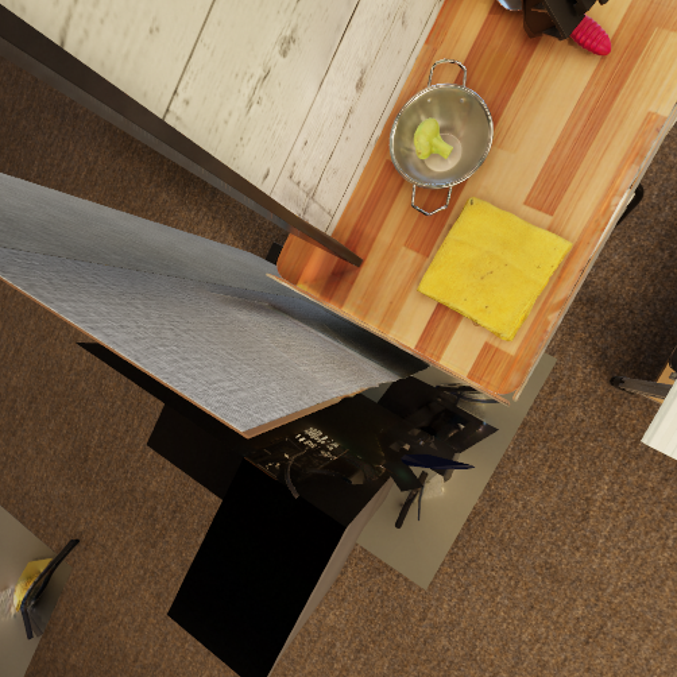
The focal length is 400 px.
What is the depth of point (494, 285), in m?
0.381
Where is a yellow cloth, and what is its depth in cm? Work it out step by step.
Location: (475, 279)
Opposite edges: (465, 316), (521, 219)
Size in pixels = √((521 - 465)² + (316 - 219)²) = 112 px
Physical size ≈ 10.3 cm
Distance from the camera = focal length · physical size / size in pixels = 400 · 10.3 / 112 = 36.8 cm
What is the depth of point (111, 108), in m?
0.166
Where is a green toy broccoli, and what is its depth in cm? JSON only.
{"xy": [426, 128], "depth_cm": 38.0}
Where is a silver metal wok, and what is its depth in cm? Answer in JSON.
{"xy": [476, 132], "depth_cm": 38.6}
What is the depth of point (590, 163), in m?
0.369
